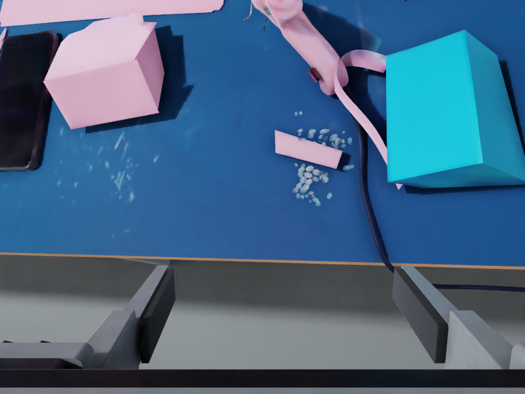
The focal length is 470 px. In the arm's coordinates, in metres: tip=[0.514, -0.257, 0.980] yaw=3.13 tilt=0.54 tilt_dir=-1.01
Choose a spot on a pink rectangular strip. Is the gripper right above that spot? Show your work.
Pink rectangular strip: pixel (307, 154)
Going straight down, the gripper lands at: (395, 301)
Gap right in the image: about -0.033 m
Gap up in the image: about 0.119 m
Image right, in the arm's axes = (cos(yaw), sin(yaw)) = (cos(3.13), sin(3.13)) = (-1.000, 0.012)
Image up, in the arm's axes = (-sin(yaw), cos(yaw)) = (-0.012, -1.000)
Move = gap right * image right + gap up * image up = -0.033 * (-1.000, 0.012) + 0.119 * (-0.012, -1.000) = (0.032, -0.119) m
New position = tip + move = (0.514, -0.257) + (0.032, -0.119) = (0.546, -0.376) m
Distance to move = sqrt(0.032^2 + (-0.119)^2) = 0.123 m
Lined up (within 0.02 m)? 0.123 >= 0.02, so no
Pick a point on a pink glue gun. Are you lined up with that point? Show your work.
Pink glue gun: pixel (324, 74)
Going straight down, the gripper lands at: (395, 301)
Gap right in the image: about -0.013 m
Gap up in the image: about 0.181 m
Image right, in the arm's axes = (cos(yaw), sin(yaw)) = (cos(3.13), sin(3.13)) = (-1.000, 0.012)
Image up, in the arm's axes = (-sin(yaw), cos(yaw)) = (-0.012, -1.000)
Move = gap right * image right + gap up * image up = -0.013 * (-1.000, 0.012) + 0.181 * (-0.012, -1.000) = (0.011, -0.181) m
New position = tip + move = (0.514, -0.257) + (0.011, -0.181) = (0.525, -0.438) m
Distance to move = sqrt(0.011^2 + (-0.181)^2) = 0.181 m
Lined up (within 0.02 m)? 0.181 >= 0.02, so no
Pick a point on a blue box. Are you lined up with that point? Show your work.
Blue box: pixel (435, 135)
Going straight down, the gripper lands at: (395, 301)
Gap right in the image: about 0.068 m
Gap up in the image: about 0.111 m
Image right, in the arm's axes = (cos(yaw), sin(yaw)) = (cos(3.13), sin(3.13)) = (-1.000, 0.012)
Image up, in the arm's axes = (-sin(yaw), cos(yaw)) = (-0.012, -1.000)
Move = gap right * image right + gap up * image up = 0.068 * (-1.000, 0.012) + 0.111 * (-0.012, -1.000) = (-0.069, -0.110) m
New position = tip + move = (0.514, -0.257) + (-0.069, -0.110) = (0.445, -0.367) m
Distance to move = sqrt((-0.069)^2 + (-0.110)^2) = 0.130 m
Lined up (within 0.02 m)? 0.130 >= 0.02, so no
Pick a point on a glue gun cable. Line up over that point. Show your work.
Glue gun cable: pixel (356, 121)
Going straight down, the gripper lands at: (395, 301)
Gap right in the image: about 0.008 m (as if seen from straight overhead; perspective puts the point's pixel left of the landing spot)
Gap up in the image: about 0.143 m
Image right, in the arm's axes = (cos(yaw), sin(yaw)) = (cos(3.13), sin(3.13)) = (-1.000, 0.012)
Image up, in the arm's axes = (-sin(yaw), cos(yaw)) = (-0.012, -1.000)
Move = gap right * image right + gap up * image up = 0.008 * (-1.000, 0.012) + 0.143 * (-0.012, -1.000) = (-0.010, -0.143) m
New position = tip + move = (0.514, -0.257) + (-0.010, -0.143) = (0.504, -0.400) m
Distance to move = sqrt((-0.010)^2 + (-0.143)^2) = 0.143 m
Already lined up (within 0.02 m)? 0.143 >= 0.02, so no
